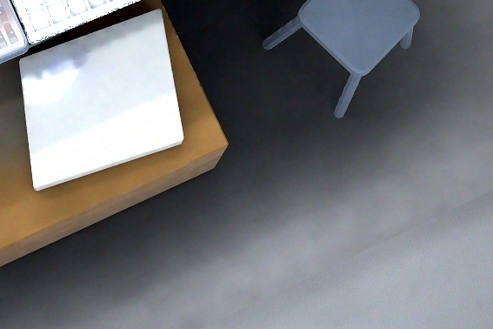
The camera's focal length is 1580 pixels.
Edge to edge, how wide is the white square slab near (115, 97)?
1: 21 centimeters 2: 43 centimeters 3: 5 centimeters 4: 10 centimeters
2
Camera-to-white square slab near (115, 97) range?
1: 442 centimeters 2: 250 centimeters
1
